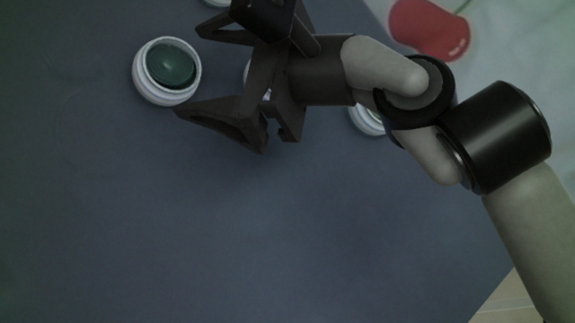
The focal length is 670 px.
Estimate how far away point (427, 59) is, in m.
0.477
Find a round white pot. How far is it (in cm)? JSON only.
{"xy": [171, 84], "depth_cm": 62.0}
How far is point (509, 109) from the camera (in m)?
0.435
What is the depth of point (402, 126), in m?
0.470
